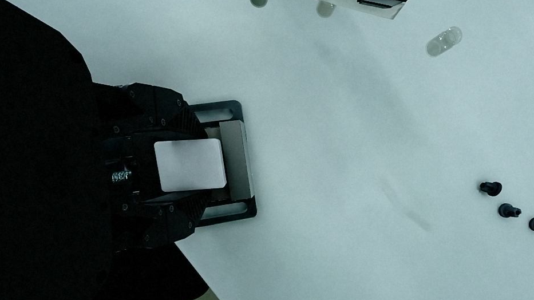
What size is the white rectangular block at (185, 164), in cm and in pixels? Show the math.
Real size ~ 5.5 cm
Edges: (158, 167), (223, 162)
Size in pixels = sqrt((223 - 158)**2 + (167 - 162)**2) = 65 px
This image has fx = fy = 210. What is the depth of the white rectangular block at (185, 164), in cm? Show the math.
Distance = focal length * real size / size in pixels = 210 * 5.5 / 65 = 17.8 cm
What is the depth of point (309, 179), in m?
0.26
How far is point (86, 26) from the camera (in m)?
0.23
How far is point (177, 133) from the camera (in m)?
0.15
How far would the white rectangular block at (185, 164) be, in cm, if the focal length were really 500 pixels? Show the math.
Distance = focal length * real size / size in pixels = 500 * 5.5 / 65 = 42.3 cm
